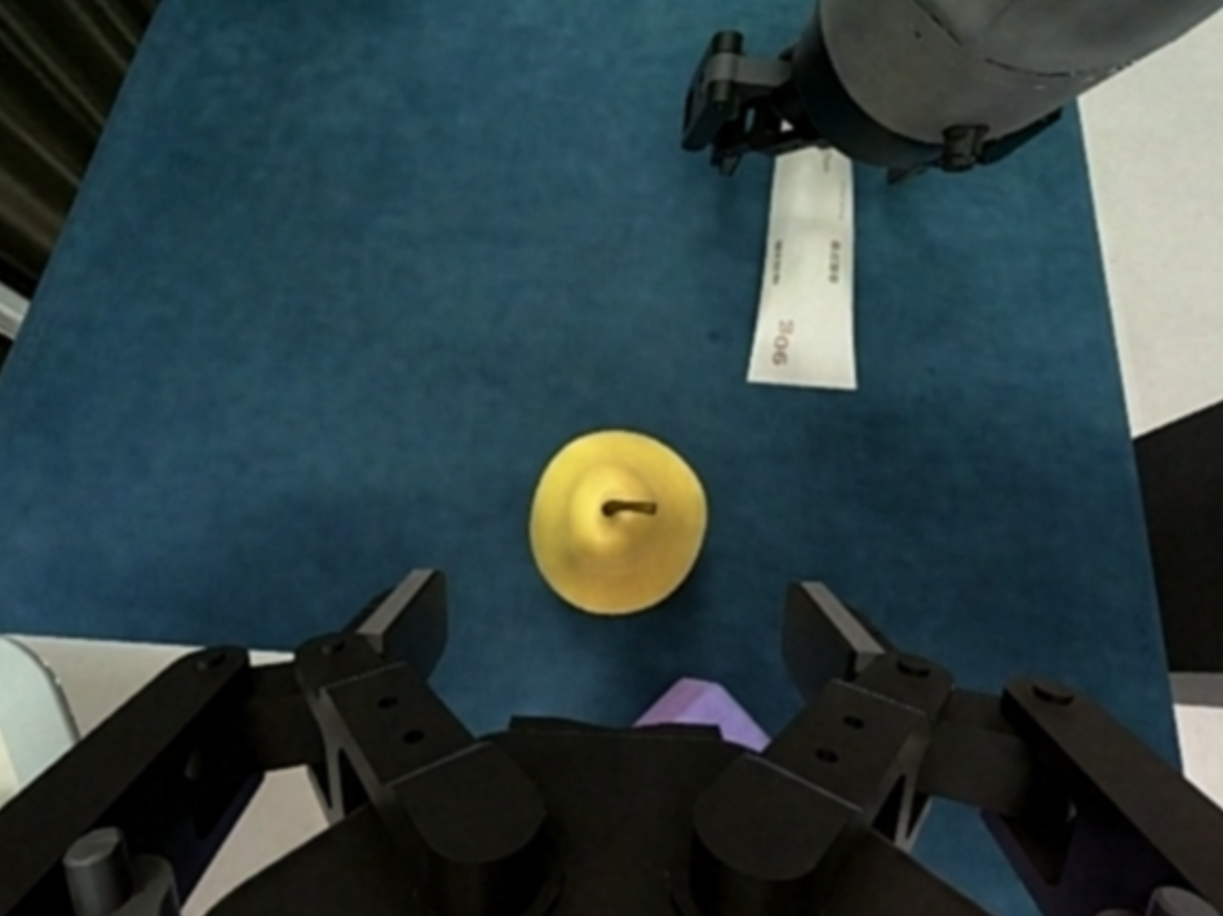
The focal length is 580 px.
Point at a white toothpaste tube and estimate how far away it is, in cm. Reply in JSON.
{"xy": [795, 286], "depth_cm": 30.5}
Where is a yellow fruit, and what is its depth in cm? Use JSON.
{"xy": [644, 545], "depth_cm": 19.2}
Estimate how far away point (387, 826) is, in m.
0.063
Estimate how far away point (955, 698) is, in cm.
9.8
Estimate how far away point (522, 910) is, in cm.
5.4
